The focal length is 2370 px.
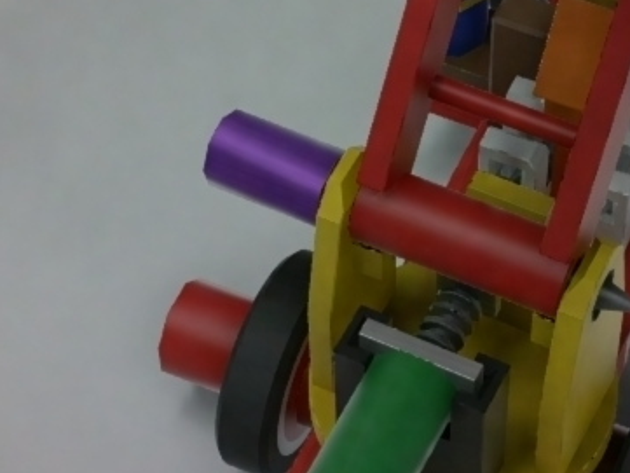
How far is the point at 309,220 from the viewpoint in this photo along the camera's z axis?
0.433 meters

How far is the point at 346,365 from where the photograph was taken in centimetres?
42.8

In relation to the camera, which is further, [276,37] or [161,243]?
[276,37]

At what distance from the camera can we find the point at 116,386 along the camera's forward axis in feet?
1.717

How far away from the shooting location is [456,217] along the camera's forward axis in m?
0.421

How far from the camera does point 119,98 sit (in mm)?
573

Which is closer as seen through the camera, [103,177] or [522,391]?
[522,391]

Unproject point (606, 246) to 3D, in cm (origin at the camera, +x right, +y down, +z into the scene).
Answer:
(5.1, 0.2, 41.4)

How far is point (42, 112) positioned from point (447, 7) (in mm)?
180

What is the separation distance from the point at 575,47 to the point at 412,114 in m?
0.049

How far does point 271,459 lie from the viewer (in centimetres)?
48.5

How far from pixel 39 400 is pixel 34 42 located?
10.6cm

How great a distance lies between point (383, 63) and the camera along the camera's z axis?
1.894ft

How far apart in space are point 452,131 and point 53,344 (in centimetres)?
10.9

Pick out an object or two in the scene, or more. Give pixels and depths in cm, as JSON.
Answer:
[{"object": "ladder", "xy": [515, 260], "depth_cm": 41.6}, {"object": "green cylinder", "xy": [419, 405], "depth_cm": 41.7}]

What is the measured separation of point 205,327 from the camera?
49.1 centimetres

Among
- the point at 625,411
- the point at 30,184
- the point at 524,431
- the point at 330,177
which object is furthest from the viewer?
the point at 30,184

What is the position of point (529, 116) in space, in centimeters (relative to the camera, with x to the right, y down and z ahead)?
(3.8, -2.1, 41.8)
